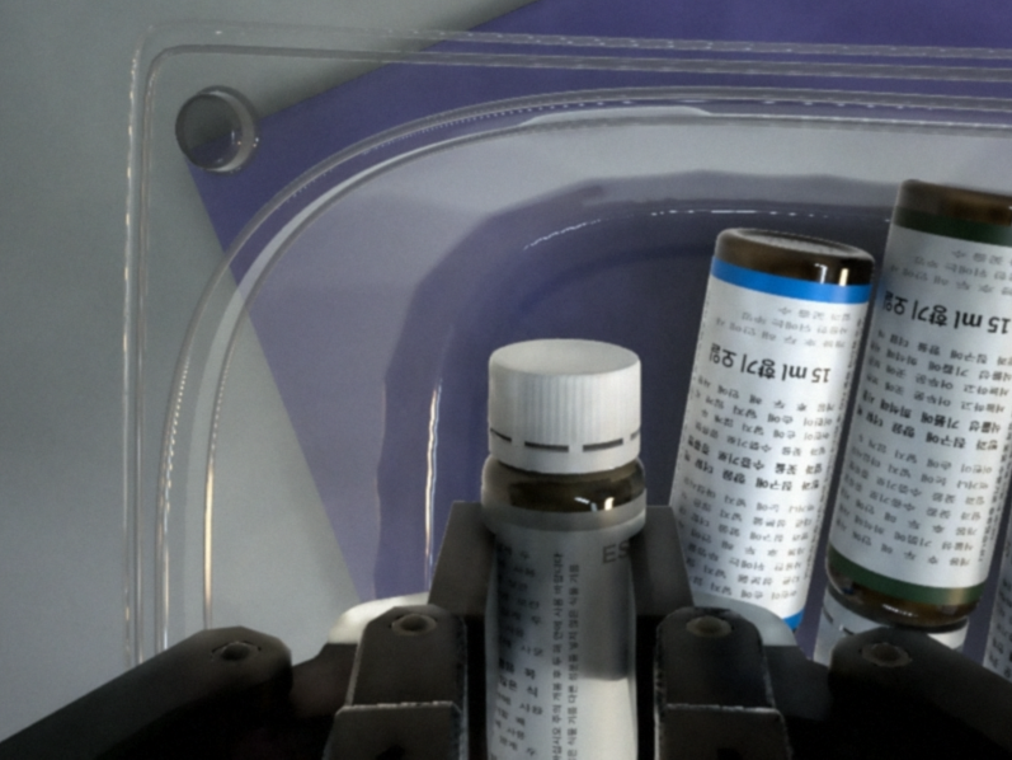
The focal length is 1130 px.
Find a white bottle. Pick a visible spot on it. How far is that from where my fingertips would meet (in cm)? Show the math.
Where the fingertips would meet: at (563, 567), depth ≈ 17.4 cm
White bottle: at (762, 350), depth ≈ 16.1 cm
Forward = object depth − fingertip depth = 16.1 − 17.4 = -1.3 cm
Right of the fingertips ≈ 2.8 cm
Down from the fingertips ≈ -3.3 cm
Total distance = √(forward² + right² + down²) = √((-1.3)² + 2.8² + (-3.3)²) = 4.5 cm
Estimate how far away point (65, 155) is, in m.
0.214
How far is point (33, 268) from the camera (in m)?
0.220
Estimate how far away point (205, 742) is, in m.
0.119
